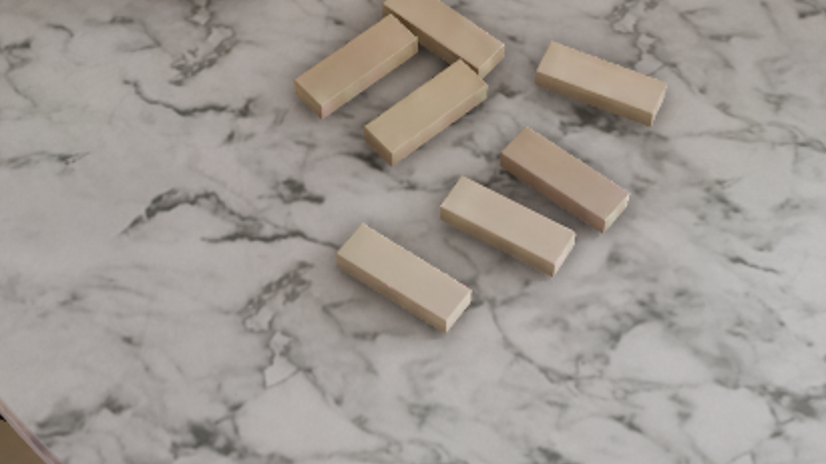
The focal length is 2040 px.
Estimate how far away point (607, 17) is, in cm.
126.3
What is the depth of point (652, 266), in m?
1.172
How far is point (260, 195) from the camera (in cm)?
117.2
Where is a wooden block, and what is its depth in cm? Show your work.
Position in the image: (441, 93)
Opposite edges: (373, 149), (478, 74)
Size in the image = √((478 - 373)² + (149 - 74)²) = 129 px
Real size ≈ 7.8 cm
Depth = focal length · real size / size in the image = 2040 · 7.8 / 129 = 123.3 cm
